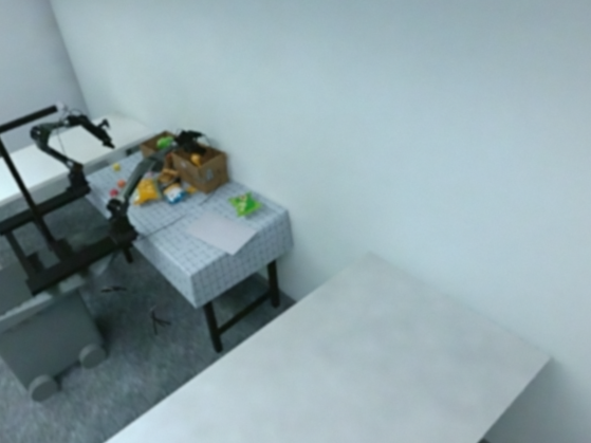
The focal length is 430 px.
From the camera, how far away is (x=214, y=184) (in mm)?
2376

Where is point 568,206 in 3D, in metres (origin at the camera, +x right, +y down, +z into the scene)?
(0.707, -0.041, 1.299)

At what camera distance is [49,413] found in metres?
2.141

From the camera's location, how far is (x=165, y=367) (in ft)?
7.771

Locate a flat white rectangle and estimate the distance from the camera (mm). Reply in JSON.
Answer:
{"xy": [219, 231], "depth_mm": 2103}

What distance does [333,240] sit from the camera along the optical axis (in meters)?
2.090

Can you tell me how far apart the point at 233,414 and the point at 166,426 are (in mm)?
216

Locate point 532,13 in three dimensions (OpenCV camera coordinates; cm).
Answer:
(53.9, -48.9, 111.7)

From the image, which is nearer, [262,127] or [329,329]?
[329,329]

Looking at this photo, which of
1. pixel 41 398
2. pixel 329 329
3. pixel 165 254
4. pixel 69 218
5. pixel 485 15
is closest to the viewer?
pixel 485 15

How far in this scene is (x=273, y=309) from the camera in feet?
8.824

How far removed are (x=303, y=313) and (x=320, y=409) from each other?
379 millimetres

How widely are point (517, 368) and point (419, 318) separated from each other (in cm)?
31.3

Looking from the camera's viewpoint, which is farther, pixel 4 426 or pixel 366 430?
pixel 4 426

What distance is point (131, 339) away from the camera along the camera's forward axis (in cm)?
251.0

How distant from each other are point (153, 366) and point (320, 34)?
1.924m

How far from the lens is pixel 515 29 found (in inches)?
45.54

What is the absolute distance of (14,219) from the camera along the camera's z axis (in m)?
2.151
